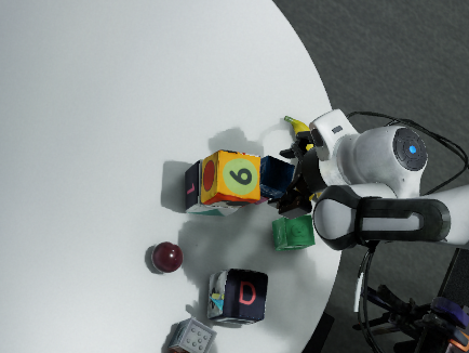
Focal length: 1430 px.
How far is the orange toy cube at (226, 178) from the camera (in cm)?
250.9
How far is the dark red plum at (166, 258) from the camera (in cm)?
244.5
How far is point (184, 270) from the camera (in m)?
2.461
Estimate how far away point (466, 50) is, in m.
3.729
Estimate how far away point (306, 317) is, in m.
2.544
